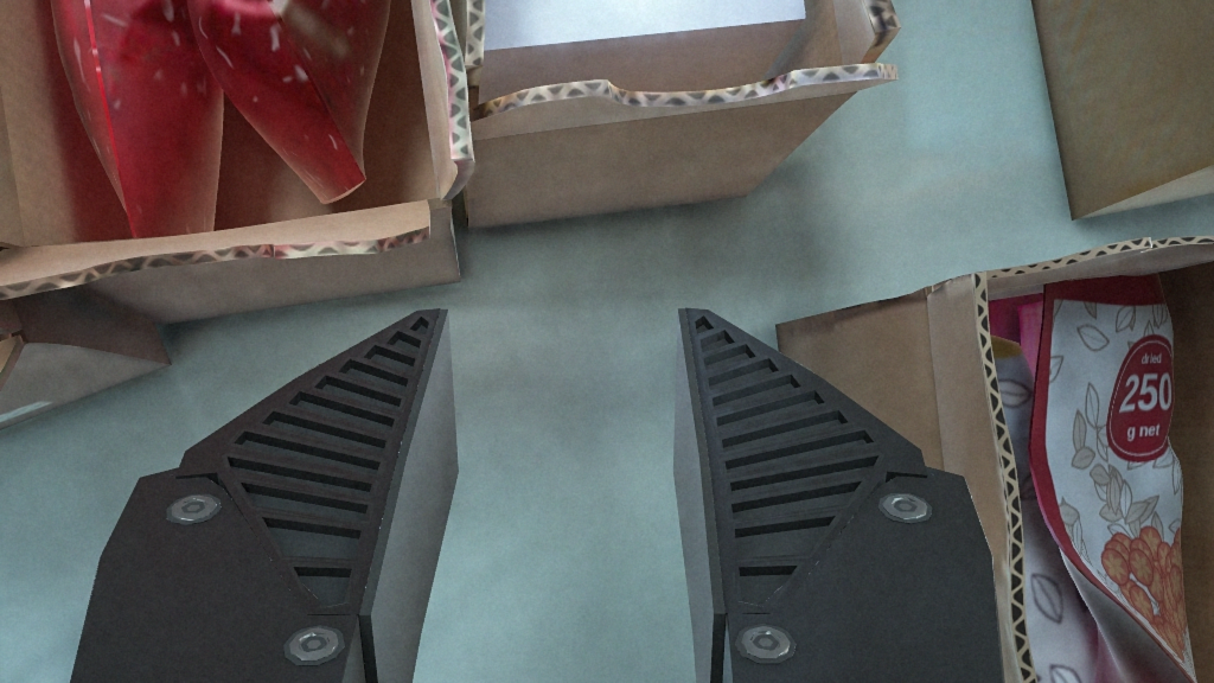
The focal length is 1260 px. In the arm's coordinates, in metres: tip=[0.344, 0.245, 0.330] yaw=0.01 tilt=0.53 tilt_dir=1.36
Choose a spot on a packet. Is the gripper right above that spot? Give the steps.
Packet: at (1111, 426)
Where the gripper would land: (493, 393)
Error right in the picture ≈ 0.188 m
Error up in the picture ≈ -0.010 m
Picture right, in the arm's axes = (cos(yaw), sin(yaw)) = (cos(0.01), sin(0.01)) = (1.000, 0.010)
Picture up, in the arm's axes = (-sin(yaw), cos(yaw)) = (-0.010, 1.000)
Move = error right × picture right + error up × picture up = 0.188 × (1.000, 0.010) + (-0.010) × (-0.010, 1.000) = (0.188, -0.008) m
New position = tip + move = (0.344, 0.245) + (0.188, -0.008) = (0.532, 0.237) m
Length of the move = √(0.188² + (-0.008)²) = 0.188 m
Lined up (within 0.02 m)? 0.188 ≥ 0.02, so no
